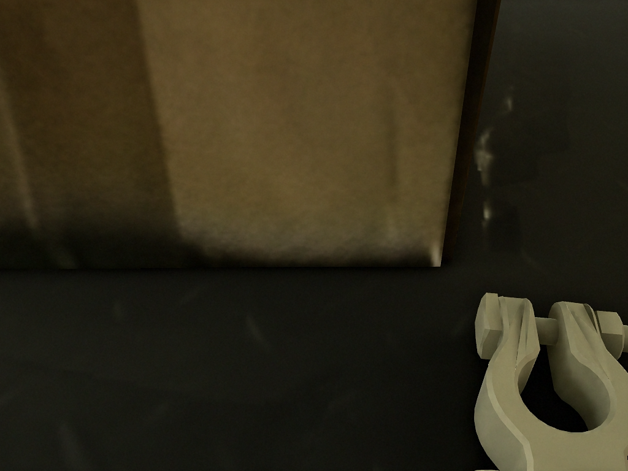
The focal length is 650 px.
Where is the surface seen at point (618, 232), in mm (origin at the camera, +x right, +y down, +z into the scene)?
(83, -1, 175)

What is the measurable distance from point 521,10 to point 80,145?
21.0 centimetres

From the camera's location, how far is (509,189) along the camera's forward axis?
18.9 centimetres

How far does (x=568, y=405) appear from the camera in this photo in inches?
5.38

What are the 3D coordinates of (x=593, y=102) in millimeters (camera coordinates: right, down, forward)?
(96, -46, 223)

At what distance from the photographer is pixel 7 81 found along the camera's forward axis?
126mm

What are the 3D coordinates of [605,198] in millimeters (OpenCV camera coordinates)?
(84, -11, 186)

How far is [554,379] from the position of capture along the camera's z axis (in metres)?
0.138

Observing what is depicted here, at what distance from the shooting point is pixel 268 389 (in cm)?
13.9

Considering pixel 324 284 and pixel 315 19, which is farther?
pixel 324 284

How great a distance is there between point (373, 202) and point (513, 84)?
0.110 m

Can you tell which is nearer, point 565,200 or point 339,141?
point 339,141

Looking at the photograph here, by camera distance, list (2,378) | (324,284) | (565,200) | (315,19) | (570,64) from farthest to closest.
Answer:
(570,64) > (565,200) > (324,284) > (2,378) > (315,19)

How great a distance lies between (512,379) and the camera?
0.403ft

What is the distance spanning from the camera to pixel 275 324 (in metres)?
0.152

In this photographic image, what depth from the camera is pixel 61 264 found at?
162 millimetres

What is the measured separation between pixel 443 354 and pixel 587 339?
0.031m

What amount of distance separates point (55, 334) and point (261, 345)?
48mm

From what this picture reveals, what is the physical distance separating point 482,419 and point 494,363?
1.1 cm

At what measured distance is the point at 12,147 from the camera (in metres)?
0.137

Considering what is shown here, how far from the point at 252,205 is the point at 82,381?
0.175ft

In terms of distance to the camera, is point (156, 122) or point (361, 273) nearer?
point (156, 122)

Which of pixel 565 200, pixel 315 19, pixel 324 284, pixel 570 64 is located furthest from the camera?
pixel 570 64
